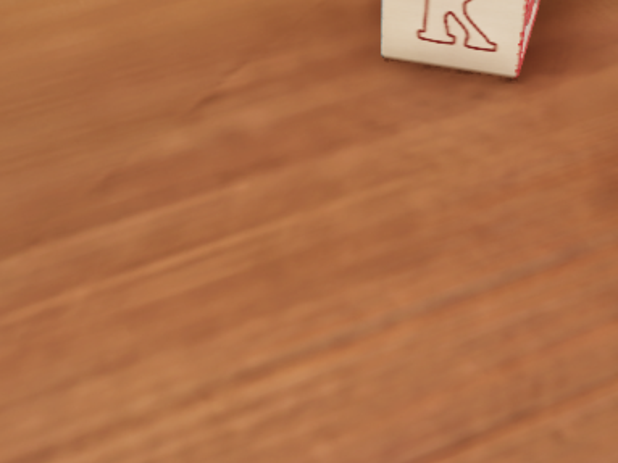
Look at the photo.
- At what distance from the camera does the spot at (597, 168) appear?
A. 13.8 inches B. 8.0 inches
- B
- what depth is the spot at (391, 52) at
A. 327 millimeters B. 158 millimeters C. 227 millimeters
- C
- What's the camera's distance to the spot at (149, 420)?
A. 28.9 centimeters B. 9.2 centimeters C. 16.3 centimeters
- C
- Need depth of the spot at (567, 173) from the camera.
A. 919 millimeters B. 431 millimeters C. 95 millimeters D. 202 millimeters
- D
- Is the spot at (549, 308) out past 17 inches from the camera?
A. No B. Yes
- A
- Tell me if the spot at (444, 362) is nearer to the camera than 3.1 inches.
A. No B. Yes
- A
